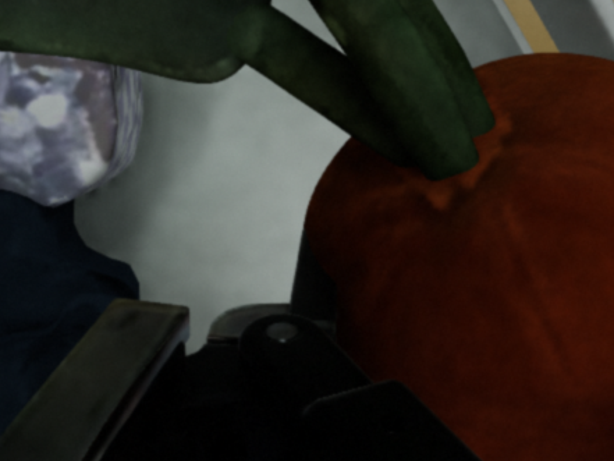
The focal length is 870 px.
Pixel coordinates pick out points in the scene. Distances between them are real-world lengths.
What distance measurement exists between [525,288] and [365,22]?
0.147 ft

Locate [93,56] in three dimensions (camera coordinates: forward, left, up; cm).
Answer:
(15.2, 3.7, 3.1)

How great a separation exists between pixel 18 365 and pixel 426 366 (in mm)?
158

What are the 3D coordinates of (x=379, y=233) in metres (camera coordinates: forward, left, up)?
(0.136, -0.011, 0.000)

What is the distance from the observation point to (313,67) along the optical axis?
0.14 metres

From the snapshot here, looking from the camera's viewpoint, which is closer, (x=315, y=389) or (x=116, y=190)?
(x=315, y=389)

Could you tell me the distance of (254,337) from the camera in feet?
0.39

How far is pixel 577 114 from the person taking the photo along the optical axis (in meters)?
0.14

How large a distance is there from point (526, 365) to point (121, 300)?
5.7cm

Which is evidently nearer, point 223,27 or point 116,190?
point 223,27

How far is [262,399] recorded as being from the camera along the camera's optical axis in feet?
0.39

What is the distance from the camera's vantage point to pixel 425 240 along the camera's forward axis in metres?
0.13

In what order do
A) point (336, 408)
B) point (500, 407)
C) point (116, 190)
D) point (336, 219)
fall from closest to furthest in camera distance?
1. point (336, 408)
2. point (500, 407)
3. point (336, 219)
4. point (116, 190)

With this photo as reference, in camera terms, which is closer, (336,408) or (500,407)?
(336,408)

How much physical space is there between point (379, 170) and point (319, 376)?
45 millimetres

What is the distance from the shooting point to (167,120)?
398 millimetres

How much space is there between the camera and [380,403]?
98 mm

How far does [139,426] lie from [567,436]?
0.06 m

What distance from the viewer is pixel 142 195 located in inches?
15.77

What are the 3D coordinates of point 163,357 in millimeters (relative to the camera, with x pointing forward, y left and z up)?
(112, 18, -16)

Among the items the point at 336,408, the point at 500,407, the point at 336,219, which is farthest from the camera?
the point at 336,219

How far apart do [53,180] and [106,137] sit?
23mm

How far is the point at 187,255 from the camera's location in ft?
1.33
